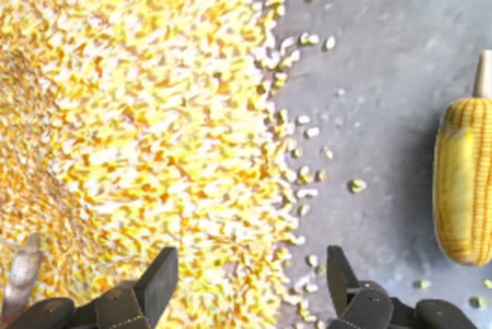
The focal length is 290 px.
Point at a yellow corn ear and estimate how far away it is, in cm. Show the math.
Pixel: (463, 134)
Opposite edges: (467, 267), (478, 63)
Size in pixels = sqrt((478 - 467)^2 + (267 - 63)^2) = 204 px
Physical size: about 19.5 cm
Distance from the camera = focal length * physical size / size in pixels = 290 * 19.5 / 204 = 27.7 cm
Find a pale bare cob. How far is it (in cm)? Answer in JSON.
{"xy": [13, 302], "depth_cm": 40.1}
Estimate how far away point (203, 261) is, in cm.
38.8
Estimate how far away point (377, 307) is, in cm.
9.5
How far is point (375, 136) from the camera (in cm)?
33.0
